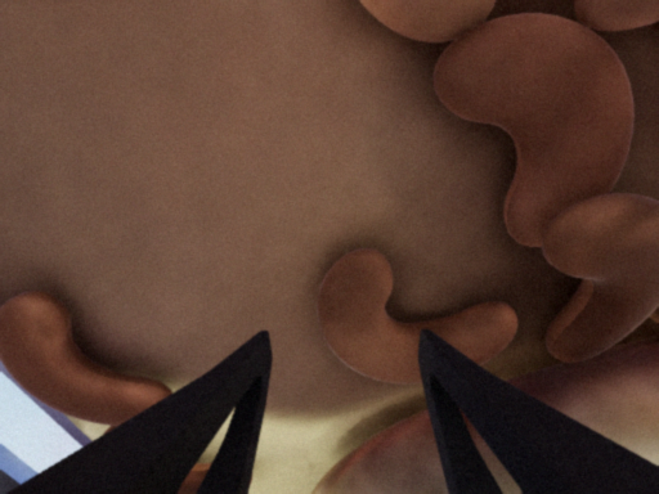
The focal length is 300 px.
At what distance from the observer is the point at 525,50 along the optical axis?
0.086 meters

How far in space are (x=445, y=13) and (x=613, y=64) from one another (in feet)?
0.170

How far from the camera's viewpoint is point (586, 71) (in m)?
0.087

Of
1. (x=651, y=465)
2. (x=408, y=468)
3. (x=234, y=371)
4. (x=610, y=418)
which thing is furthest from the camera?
(x=408, y=468)

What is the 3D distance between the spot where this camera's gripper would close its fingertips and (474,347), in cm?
6.5

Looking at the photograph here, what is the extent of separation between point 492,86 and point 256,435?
0.130 meters

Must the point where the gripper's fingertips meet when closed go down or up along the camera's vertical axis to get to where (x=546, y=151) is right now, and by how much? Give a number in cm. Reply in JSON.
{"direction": "up", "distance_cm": 6.7}

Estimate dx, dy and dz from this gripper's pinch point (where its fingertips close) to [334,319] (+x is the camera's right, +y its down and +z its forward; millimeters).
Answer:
(-3, -4, 20)

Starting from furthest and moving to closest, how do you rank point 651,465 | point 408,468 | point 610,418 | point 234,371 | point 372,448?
point 372,448, point 408,468, point 610,418, point 234,371, point 651,465

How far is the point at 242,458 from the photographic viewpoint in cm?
8.5

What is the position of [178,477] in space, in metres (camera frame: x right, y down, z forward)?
(-0.027, 0.041, 0.053)

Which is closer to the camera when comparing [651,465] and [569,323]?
[651,465]

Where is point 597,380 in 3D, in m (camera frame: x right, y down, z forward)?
(0.117, 0.058, 0.131)

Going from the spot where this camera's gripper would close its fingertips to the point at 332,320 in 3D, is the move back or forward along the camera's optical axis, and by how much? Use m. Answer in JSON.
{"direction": "forward", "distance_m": 0.020}

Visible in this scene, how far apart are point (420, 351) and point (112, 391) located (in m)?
0.165

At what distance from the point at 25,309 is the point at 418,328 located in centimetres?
18.5

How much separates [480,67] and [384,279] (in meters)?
0.079

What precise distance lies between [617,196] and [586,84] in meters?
0.036

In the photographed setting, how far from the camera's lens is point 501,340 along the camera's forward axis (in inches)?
5.23

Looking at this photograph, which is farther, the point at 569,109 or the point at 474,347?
the point at 474,347

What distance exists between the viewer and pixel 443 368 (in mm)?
84

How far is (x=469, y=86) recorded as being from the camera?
9.2cm

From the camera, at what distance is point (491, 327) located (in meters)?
0.131

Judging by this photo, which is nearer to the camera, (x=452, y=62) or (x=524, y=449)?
(x=524, y=449)

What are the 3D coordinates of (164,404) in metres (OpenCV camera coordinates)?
(-0.035, 0.033, 0.063)

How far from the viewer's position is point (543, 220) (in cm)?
10.8

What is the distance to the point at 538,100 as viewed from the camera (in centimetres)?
9.1
